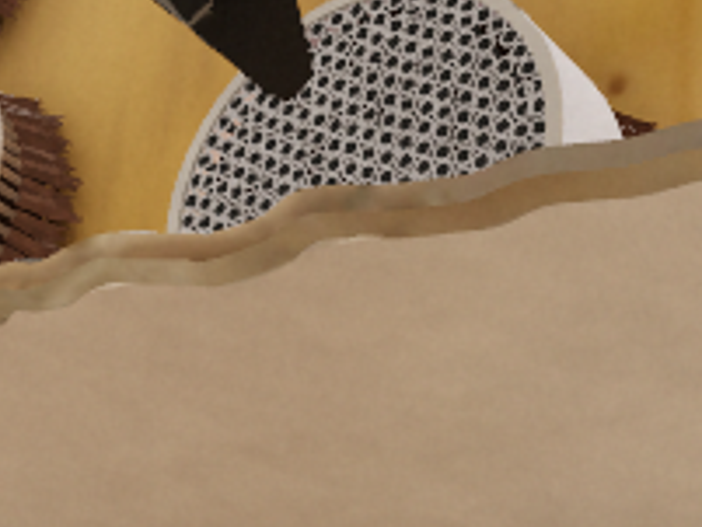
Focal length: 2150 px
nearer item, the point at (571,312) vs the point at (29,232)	The point at (571,312)
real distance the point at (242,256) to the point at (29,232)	286 millimeters
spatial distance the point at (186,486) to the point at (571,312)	80 millimeters
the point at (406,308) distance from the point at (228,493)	66 millimeters
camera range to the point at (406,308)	245 millimeters
